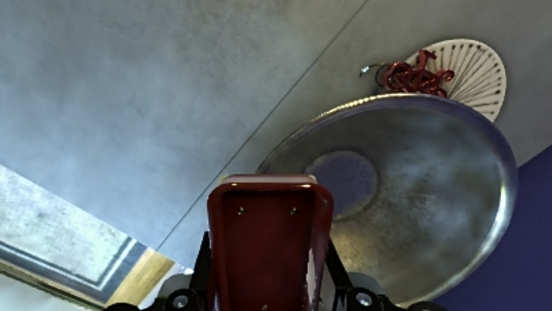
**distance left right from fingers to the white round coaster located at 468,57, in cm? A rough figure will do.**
right 16

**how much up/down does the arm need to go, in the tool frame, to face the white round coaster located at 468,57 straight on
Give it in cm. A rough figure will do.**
up 9

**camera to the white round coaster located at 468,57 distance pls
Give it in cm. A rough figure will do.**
19

